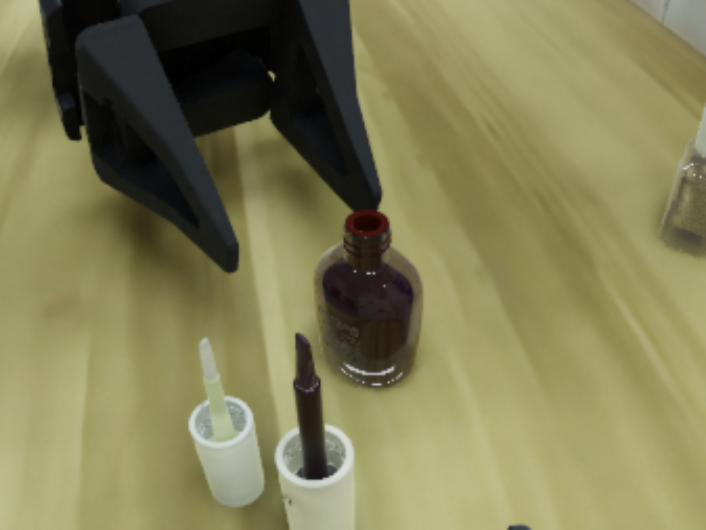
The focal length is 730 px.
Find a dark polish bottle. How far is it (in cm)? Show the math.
Pixel: (382, 315)
Edges: (314, 299), (423, 299)
Apparent span = 423 - 314 = 109 px
Real span: about 3.1 cm
Depth = focal length * real span / apparent span = 730 * 3.1 / 109 = 20.8 cm
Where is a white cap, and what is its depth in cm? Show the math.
Pixel: (325, 495)
Edges: (277, 450), (354, 450)
Apparent span = 354 - 277 = 77 px
Real span: about 1.7 cm
Depth = focal length * real span / apparent span = 730 * 1.7 / 77 = 16.1 cm
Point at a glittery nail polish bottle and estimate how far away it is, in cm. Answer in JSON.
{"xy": [702, 181], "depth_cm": 24.3}
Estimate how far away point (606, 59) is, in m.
0.40
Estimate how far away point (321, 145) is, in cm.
24.4
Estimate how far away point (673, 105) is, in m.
0.35
